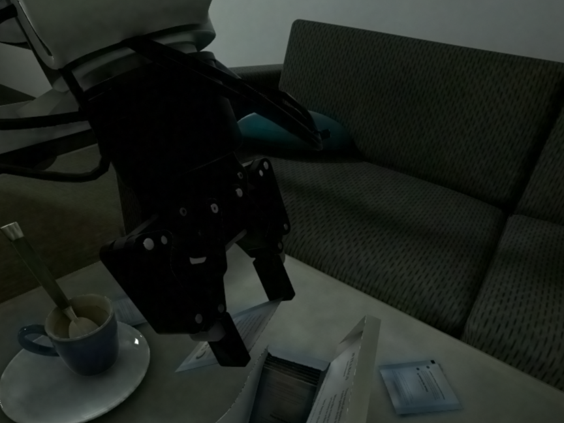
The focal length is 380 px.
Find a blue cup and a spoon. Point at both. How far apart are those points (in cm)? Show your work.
Blue cup: at (94, 357), depth: about 38.8 cm
Spoon: at (19, 239), depth: about 37.6 cm
Difference across the image: about 13.7 cm
Depth difference = 38.8 - 37.6 = 1.2 cm
Distance = sqrt(difference across the image^2 + depth difference^2) = sqrt(13.7^2 + 1.2^2) = 13.8 cm
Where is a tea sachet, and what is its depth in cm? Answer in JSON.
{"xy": [429, 393], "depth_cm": 44.4}
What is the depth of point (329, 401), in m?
0.303
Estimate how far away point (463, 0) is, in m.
1.101
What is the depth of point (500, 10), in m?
1.065
